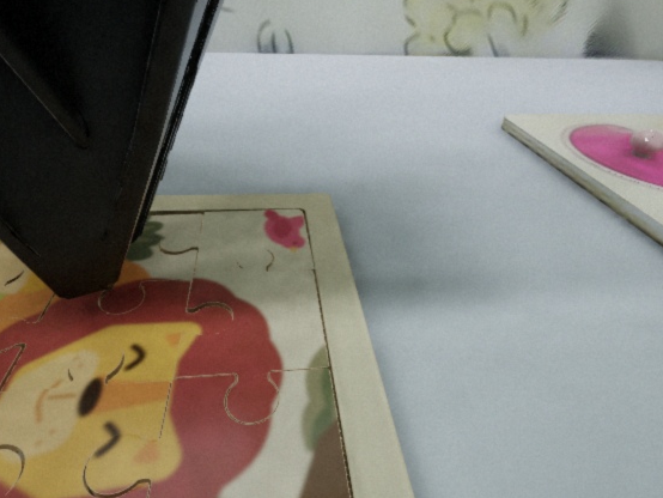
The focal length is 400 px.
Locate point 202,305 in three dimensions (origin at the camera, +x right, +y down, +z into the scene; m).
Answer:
(-0.029, 0.013, 0.090)

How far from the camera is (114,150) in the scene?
65 mm

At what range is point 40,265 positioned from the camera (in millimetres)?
75

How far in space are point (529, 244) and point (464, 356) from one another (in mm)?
55

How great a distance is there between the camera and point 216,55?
0.308 metres

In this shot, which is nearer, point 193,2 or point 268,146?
point 193,2

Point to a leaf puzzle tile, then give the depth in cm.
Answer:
(150, 265), 9.9 cm

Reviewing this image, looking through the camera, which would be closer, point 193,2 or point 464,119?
point 193,2

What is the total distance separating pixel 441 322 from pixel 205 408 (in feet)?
0.188

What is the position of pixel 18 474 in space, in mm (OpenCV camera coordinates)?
(-47, 34, 59)

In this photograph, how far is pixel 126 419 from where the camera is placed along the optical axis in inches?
2.64

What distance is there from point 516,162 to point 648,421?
12.3 cm

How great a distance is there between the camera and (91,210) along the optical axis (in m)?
0.071

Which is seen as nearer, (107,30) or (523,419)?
(107,30)

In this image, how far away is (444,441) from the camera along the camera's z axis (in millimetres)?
74

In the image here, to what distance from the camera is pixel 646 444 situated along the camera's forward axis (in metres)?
0.077

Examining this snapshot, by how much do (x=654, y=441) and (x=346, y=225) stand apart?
0.088 meters

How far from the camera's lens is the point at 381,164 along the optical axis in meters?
0.168

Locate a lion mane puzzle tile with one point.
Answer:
[291, 497]
